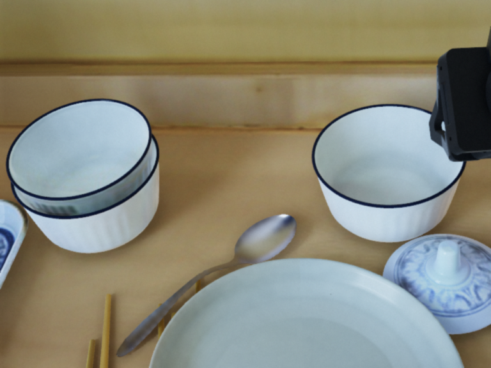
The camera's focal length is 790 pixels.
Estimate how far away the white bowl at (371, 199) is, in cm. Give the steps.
Real size ≈ 11.5 cm
Opposite edges: (346, 112), (429, 230)
Size in pixels = √((429 - 346)² + (230 - 112)²) = 144 px
Distance from the camera = focal length × real size / size in pixels = 790 × 11.5 / 144 = 63.1 cm
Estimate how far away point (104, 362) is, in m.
0.544
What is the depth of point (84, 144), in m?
0.662
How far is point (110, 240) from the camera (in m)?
0.605
